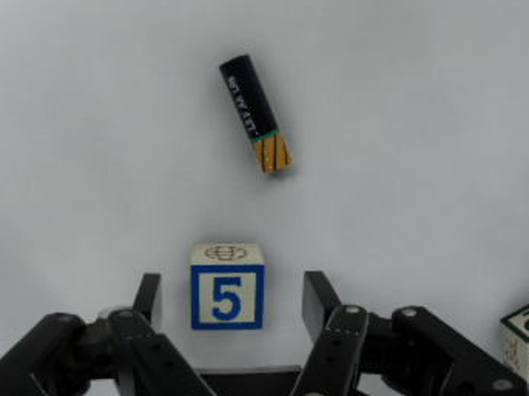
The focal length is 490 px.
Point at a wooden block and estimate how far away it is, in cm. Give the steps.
Location: (235, 301)
Edge pixels: (191, 285), (263, 285)
Size in pixels = 263 − 191 = 72 px
Real size ≈ 2.9 cm
Depth = focal length × real size / size in pixels = 490 × 2.9 / 72 = 19.7 cm
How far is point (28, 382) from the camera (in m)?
0.10
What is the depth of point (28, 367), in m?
0.11
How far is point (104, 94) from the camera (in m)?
0.21
